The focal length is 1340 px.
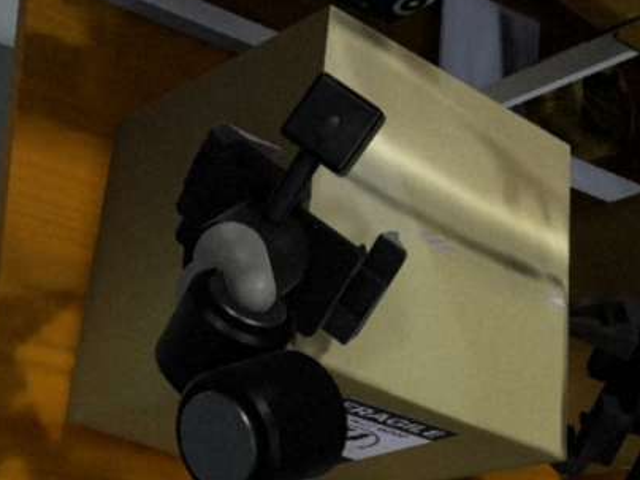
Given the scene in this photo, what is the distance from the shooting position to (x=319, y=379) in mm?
630

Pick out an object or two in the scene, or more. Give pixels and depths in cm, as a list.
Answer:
- metal rack (181, 5): 111.8 cm

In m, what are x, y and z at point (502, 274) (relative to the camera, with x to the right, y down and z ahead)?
(0.128, 0.024, 0.950)

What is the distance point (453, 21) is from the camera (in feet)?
4.629

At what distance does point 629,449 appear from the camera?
4.223 feet

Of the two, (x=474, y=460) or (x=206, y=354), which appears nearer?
(x=206, y=354)

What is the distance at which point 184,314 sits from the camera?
0.655m

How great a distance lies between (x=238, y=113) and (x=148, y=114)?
5.01 inches

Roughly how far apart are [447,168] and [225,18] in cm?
30.6

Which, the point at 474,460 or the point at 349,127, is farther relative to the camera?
the point at 474,460

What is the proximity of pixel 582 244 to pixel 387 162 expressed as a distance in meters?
0.490

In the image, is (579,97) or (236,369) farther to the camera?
(579,97)

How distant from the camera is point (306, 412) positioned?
0.613 m

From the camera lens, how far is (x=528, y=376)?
940 millimetres

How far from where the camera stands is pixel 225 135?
30.69 inches

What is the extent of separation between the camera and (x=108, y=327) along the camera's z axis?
3.192ft

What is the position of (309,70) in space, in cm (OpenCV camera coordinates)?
(-0.7, -11.3, 88.9)

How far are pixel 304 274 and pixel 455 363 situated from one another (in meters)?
0.175
